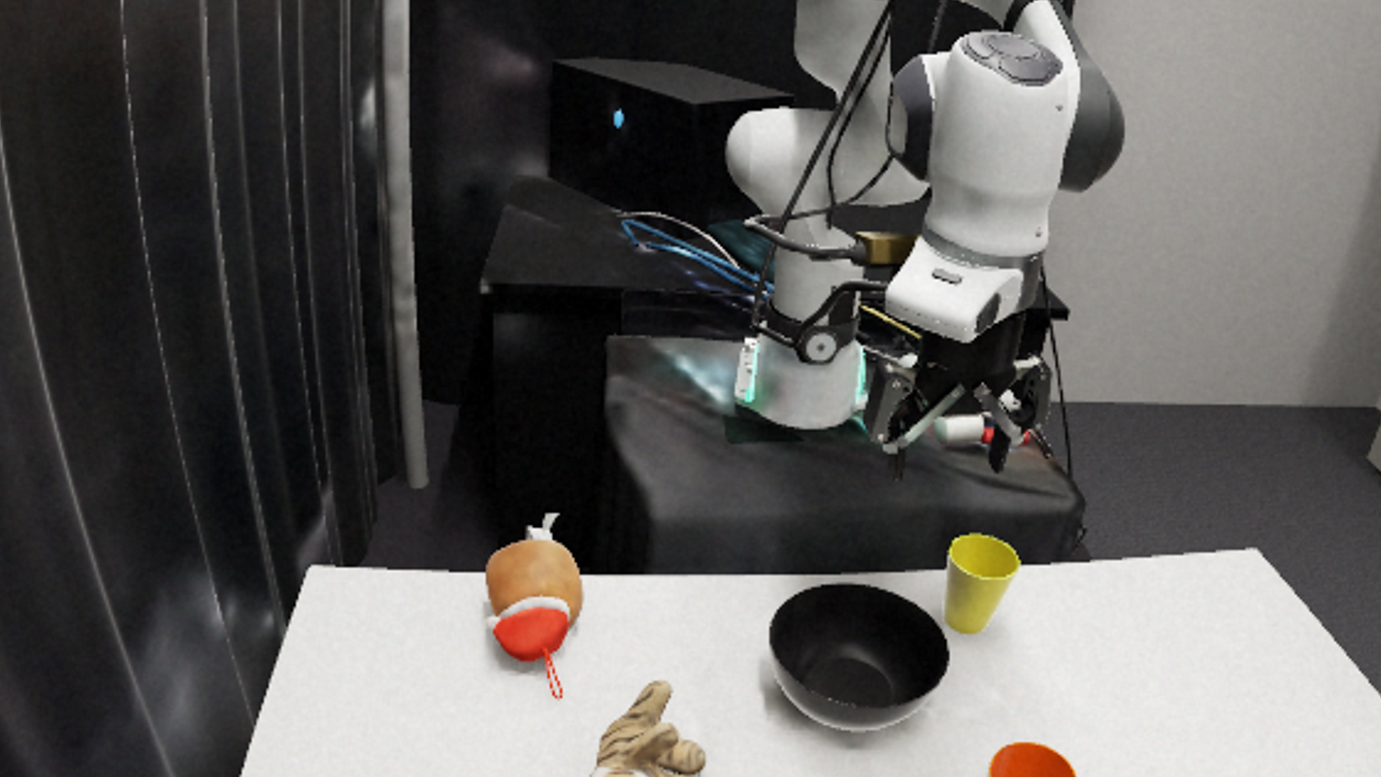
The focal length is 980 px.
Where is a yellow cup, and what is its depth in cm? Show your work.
Location: (970, 595)
Opposite edges: (973, 633), (986, 535)
Apparent size = √((986 - 973)² + (633 - 535)²) = 99 px
Physical size ≈ 10.6 cm
Depth = focal length × physical size / apparent size = 980 × 10.6 / 99 = 104.9 cm
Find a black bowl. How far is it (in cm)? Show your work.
Location: (871, 647)
Opposite edges: (770, 656), (948, 656)
Apparent size = 948 - 770 = 178 px
Physical size ≈ 17.0 cm
Depth = focal length × physical size / apparent size = 980 × 17.0 / 178 = 93.6 cm
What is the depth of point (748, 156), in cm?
108.1
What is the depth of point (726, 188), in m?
2.122
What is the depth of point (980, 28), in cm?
242.0
